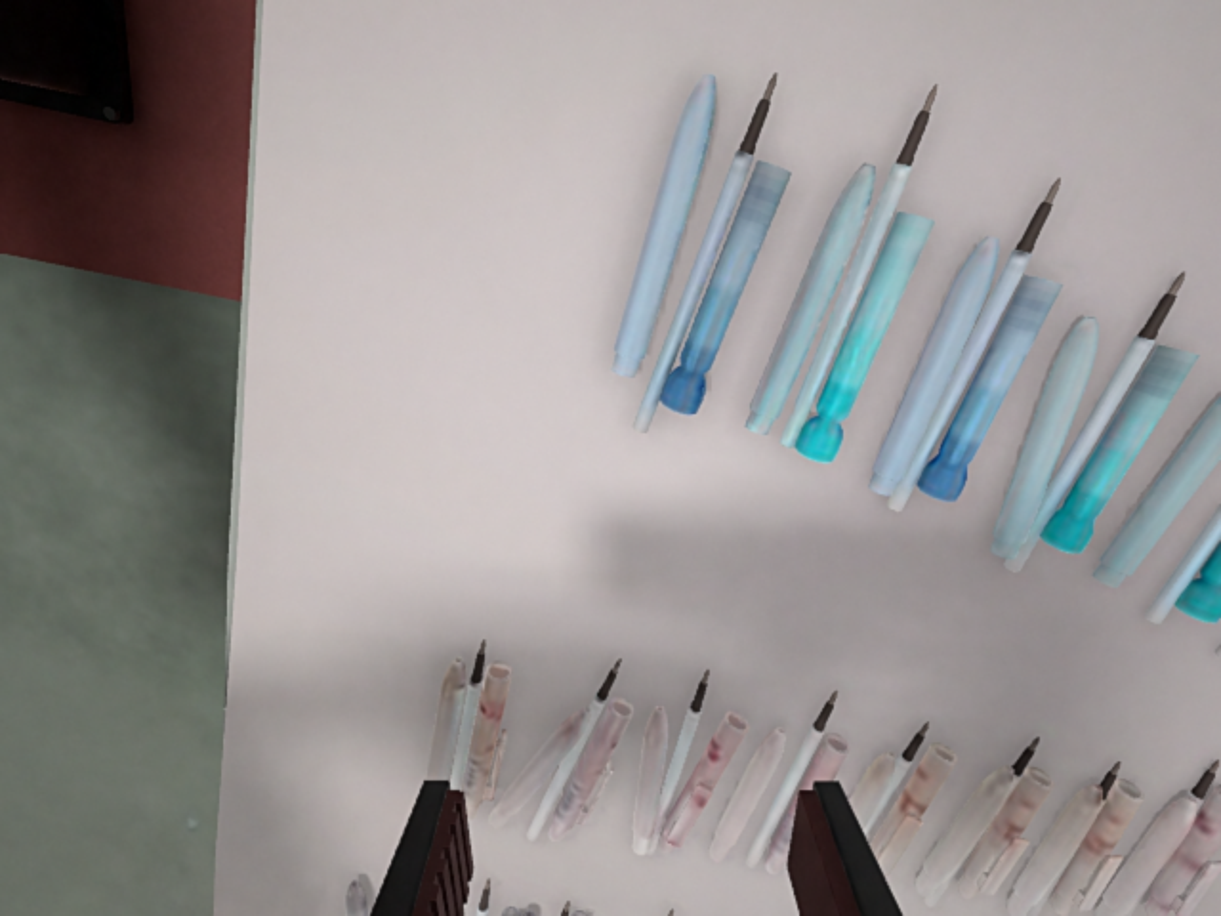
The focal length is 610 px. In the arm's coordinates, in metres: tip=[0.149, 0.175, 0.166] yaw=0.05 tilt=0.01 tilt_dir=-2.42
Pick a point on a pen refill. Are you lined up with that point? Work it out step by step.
Pen refill: pixel (827, 352)
Spot straight below the gripper: (623, 524)
Error right in the picture ≈ 0.064 m
Error up in the picture ≈ 0.066 m
Picture right, in the arm's axes = (cos(yaw), sin(yaw)) = (cos(0.05), sin(0.05)) = (0.999, 0.050)
Picture up, in the arm's axes = (-sin(yaw), cos(yaw)) = (-0.050, 0.999)
Move = error right * picture right + error up * picture up = 0.064 * (0.999, 0.050) + 0.066 * (-0.050, 0.999) = (0.061, 0.069) m
New position = tip + move = (0.149, 0.175) + (0.061, 0.069) = (0.210, 0.244) m
Distance to move = sqrt(0.061^2 + 0.069^2) = 0.092 m
Lined up (within 0.02 m)? 0.092 >= 0.02, so no
